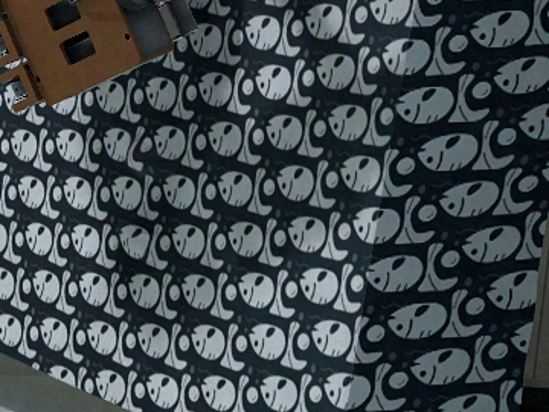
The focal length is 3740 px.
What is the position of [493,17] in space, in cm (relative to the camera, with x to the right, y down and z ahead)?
(15.8, -13.6, 270.1)

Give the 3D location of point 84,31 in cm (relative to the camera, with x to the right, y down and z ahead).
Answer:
(-14.3, -13.1, 281.3)

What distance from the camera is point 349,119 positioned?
8.938 feet

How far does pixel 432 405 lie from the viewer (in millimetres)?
2738

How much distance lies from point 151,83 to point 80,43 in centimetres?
17.2

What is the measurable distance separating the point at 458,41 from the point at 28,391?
90.1 cm

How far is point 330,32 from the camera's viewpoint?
108.38 inches

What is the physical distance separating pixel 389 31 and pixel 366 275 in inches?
6.94

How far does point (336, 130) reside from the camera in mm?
2738

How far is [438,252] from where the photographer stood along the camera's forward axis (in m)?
2.720

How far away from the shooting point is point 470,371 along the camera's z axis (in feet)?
9.029

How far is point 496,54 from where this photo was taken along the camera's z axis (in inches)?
106.65

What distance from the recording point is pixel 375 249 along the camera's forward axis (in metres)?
2.690

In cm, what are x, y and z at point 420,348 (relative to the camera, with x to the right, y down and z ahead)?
(10.6, 10.4, 272.5)

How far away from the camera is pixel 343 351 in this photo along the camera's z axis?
106.73 inches
